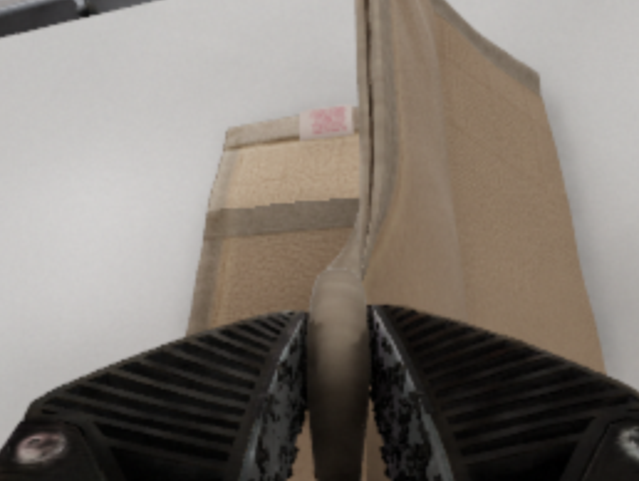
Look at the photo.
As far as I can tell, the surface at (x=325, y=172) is 35.5 cm from the camera.
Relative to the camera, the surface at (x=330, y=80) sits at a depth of 39.1 cm.
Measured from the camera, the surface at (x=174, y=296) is 34.4 cm away.
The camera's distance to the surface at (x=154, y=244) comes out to 36.3 cm.
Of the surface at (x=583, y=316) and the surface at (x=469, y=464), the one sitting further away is the surface at (x=583, y=316).
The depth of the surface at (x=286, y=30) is 41.9 cm.
